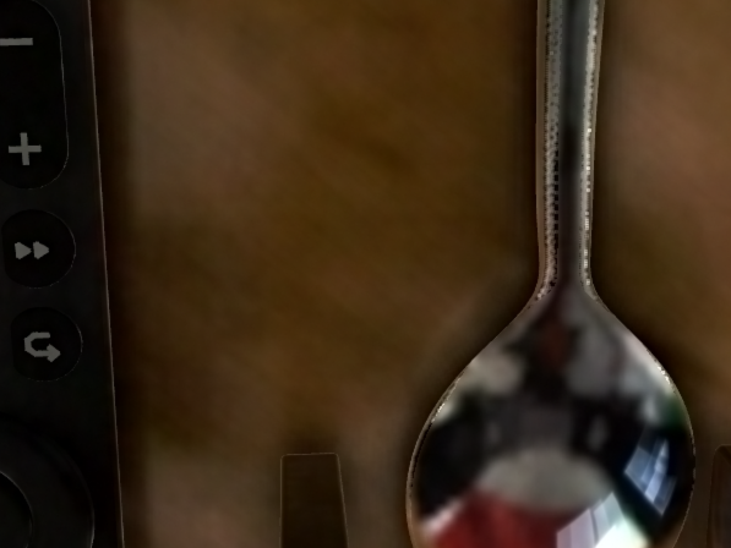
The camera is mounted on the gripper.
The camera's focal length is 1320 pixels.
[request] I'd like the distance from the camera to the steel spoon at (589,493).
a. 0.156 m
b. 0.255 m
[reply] a. 0.156 m
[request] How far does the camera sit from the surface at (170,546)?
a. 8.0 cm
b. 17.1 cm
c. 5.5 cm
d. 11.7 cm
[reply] b. 17.1 cm
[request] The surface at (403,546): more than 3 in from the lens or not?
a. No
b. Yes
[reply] b. Yes
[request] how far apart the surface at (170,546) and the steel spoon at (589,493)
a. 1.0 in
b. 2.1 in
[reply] b. 2.1 in
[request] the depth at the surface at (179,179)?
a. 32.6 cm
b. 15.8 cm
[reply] b. 15.8 cm
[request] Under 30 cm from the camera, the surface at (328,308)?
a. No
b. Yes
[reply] b. Yes
